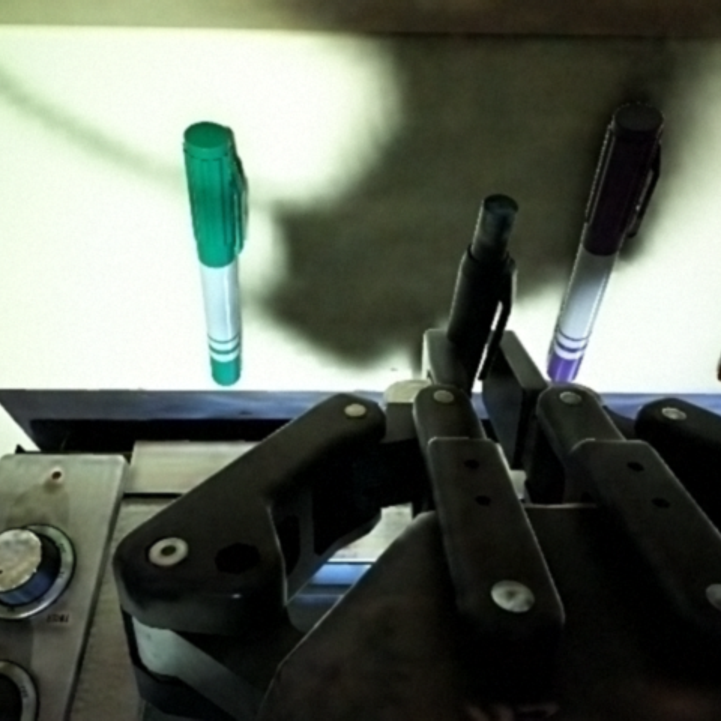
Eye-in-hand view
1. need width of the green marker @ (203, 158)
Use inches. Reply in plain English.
Something like 0.7 inches.
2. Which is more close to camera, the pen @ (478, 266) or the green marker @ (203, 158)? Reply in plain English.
The nearer one is the pen.
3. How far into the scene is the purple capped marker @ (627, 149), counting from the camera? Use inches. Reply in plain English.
The depth is 7.5 inches.
